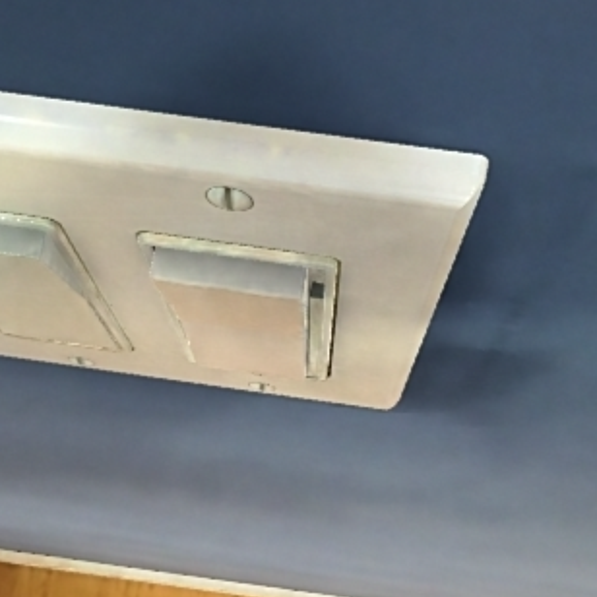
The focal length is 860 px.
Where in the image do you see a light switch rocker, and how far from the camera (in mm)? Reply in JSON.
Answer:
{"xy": [235, 313], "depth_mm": 157}

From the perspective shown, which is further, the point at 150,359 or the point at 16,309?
the point at 150,359

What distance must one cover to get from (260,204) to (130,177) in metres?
0.019

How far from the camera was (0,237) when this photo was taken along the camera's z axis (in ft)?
0.473

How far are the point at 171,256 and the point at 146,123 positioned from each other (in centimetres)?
2.8

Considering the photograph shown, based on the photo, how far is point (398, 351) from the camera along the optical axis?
0.576ft

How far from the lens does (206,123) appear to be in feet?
0.393

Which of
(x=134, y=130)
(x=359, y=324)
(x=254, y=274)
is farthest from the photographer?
(x=359, y=324)

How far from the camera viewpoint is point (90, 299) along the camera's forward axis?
0.171 m

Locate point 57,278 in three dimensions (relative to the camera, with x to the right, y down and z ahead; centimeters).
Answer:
(-4.3, -0.3, 15.5)

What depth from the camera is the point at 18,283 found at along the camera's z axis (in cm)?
16.5

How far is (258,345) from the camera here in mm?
178

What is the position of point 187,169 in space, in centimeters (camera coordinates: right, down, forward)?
(-1.5, -1.8, 12.0)

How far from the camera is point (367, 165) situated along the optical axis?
118 millimetres

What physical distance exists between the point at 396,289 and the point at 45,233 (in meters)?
0.059

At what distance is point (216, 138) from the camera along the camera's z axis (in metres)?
0.119
